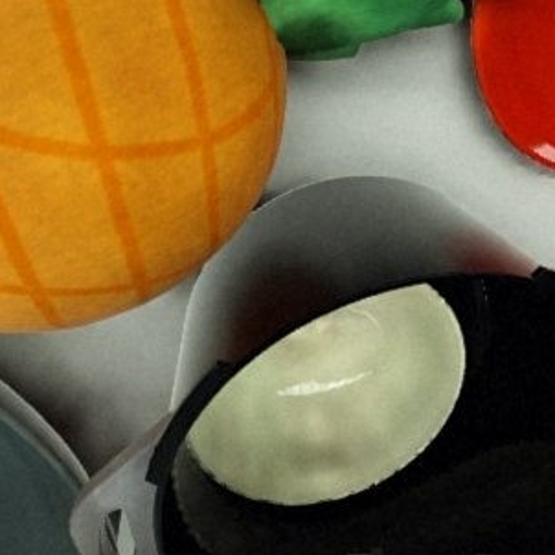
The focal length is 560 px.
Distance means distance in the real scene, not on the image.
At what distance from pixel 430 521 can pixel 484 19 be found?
15.3cm

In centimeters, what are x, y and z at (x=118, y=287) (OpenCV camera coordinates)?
(-2.8, 0.2, 10.9)

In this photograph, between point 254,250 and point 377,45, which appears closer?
point 254,250

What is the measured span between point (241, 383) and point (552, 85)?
0.449 feet

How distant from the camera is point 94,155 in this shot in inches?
3.51

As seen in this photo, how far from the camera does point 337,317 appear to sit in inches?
7.33

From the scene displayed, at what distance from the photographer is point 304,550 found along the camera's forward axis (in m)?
0.165

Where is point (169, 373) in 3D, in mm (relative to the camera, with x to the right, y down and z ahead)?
(-35, 34, 199)

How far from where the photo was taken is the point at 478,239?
0.371 ft

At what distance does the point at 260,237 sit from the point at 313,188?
2.4 cm

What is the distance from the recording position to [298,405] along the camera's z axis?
0.191 meters

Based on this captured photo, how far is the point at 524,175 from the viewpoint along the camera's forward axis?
0.182 metres

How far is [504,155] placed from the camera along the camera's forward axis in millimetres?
179

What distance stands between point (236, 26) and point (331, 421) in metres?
0.131

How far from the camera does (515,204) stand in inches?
7.33

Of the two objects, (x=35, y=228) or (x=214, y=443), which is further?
(x=214, y=443)

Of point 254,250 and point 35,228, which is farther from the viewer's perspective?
point 254,250
